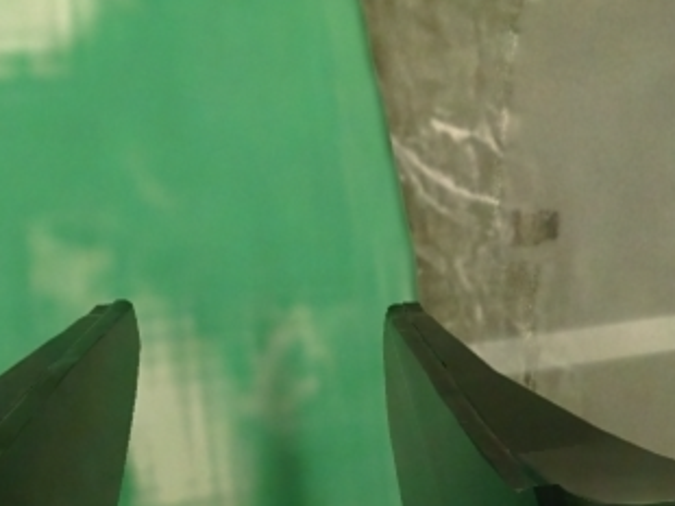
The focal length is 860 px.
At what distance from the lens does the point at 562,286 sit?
271 mm

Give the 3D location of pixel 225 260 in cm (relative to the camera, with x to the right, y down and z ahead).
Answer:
(-3.1, 0.2, 23.9)

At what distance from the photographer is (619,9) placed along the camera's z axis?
0.839ft

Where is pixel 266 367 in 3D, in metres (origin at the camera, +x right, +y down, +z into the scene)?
(-0.020, 0.032, 0.248)

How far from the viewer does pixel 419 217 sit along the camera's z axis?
0.26 m

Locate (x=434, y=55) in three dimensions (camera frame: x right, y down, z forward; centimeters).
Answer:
(2.8, -5.7, 24.7)

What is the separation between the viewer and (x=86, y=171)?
0.742 feet

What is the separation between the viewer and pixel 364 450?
260mm

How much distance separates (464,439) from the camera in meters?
0.09

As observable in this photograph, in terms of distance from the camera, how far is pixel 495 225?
26.2 cm

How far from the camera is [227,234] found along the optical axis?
237 mm

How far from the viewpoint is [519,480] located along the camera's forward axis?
7.2 cm
